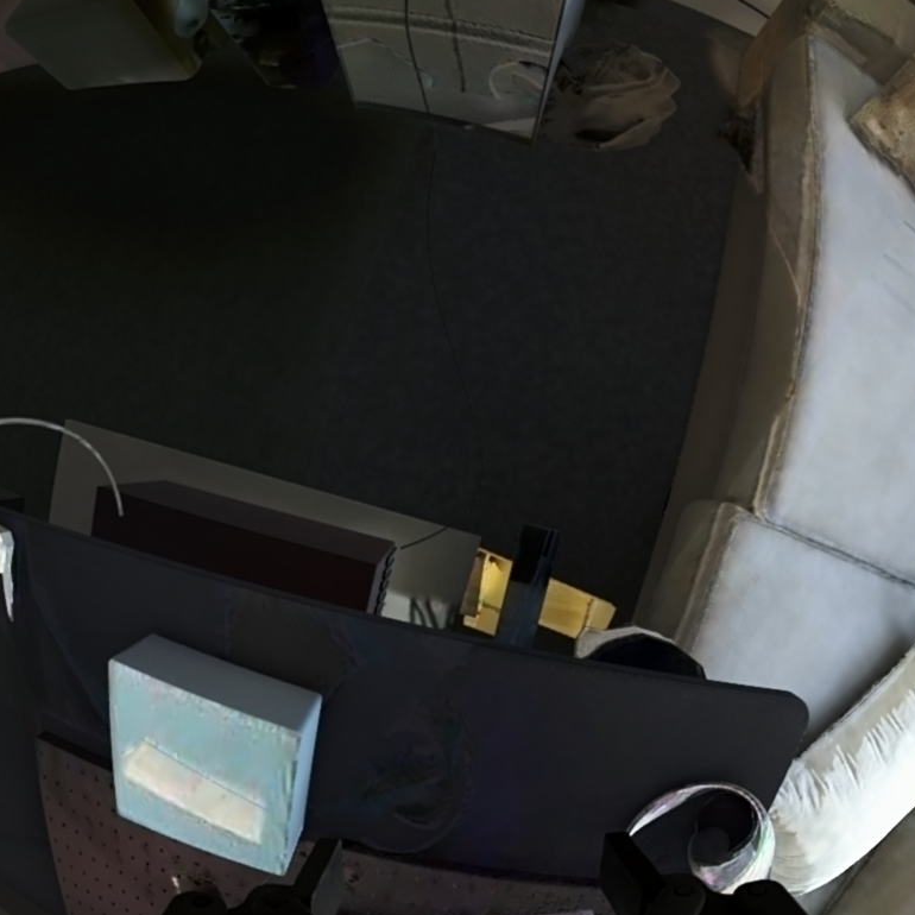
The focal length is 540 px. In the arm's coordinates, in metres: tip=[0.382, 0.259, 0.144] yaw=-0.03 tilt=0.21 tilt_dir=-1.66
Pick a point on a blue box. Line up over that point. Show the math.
Blue box: at (247, 730)
Spot straight below the gripper: (467, 690)
Gap right in the picture: about -0.110 m
Gap up in the picture: about -0.005 m
Picture right, in the arm's axes = (cos(yaw), sin(yaw)) = (cos(-0.03), sin(-0.03)) = (1.000, -0.030)
Picture up, in the arm's axes = (-sin(yaw), cos(yaw)) = (0.030, 1.000)
Move = gap right * picture right + gap up * picture up = -0.110 * (1.000, -0.030) + (-0.005) * (0.030, 1.000) = (-0.110, -0.002) m
New position = tip + move = (0.382, 0.259) + (-0.110, -0.002) = (0.272, 0.257) m
Distance to move = sqrt((-0.110)^2 + (-0.002)^2) = 0.110 m
Lined up before moving (within 0.02 m)? 0.110 >= 0.02, so no
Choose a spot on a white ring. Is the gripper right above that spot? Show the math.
White ring: at (727, 834)
Spot straight below the gripper: (467, 690)
Gap right in the picture: about 0.166 m
Gap up in the picture: about -0.099 m
Picture right, in the arm's axes = (cos(yaw), sin(yaw)) = (cos(-0.03), sin(-0.03)) = (1.000, -0.030)
Picture up, in the arm's axes = (-sin(yaw), cos(yaw)) = (0.030, 1.000)
Move = gap right * picture right + gap up * picture up = 0.166 * (1.000, -0.030) + (-0.099) * (0.030, 1.000) = (0.163, -0.104) m
New position = tip + move = (0.382, 0.259) + (0.163, -0.104) = (0.545, 0.155) m
Distance to move = sqrt(0.163^2 + (-0.104)^2) = 0.193 m
Lined up (within 0.02 m)? 0.193 >= 0.02, so no
